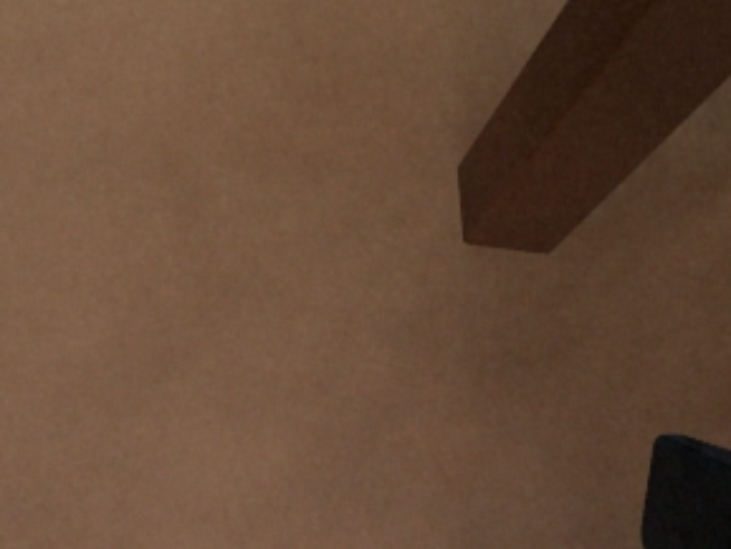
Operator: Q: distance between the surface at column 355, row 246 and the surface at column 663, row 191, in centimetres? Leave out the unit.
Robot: 24.0
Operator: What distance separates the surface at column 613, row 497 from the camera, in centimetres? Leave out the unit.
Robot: 44.7
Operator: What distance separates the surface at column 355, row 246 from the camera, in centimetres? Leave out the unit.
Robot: 47.3
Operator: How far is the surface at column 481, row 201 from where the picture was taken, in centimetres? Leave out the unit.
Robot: 47.1
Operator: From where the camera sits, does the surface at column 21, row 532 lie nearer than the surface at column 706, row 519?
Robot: No
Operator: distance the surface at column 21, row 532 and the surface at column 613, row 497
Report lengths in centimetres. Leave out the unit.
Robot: 30.8
